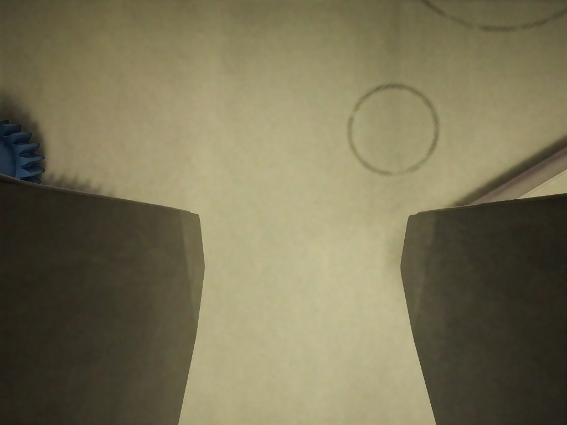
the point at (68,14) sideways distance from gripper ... Left: 0.057 m
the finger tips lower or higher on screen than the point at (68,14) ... Lower
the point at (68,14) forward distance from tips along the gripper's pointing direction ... 0.082 m
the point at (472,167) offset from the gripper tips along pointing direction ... 0.062 m
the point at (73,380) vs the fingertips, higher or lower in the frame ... Lower
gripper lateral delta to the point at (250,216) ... Left: 0.012 m
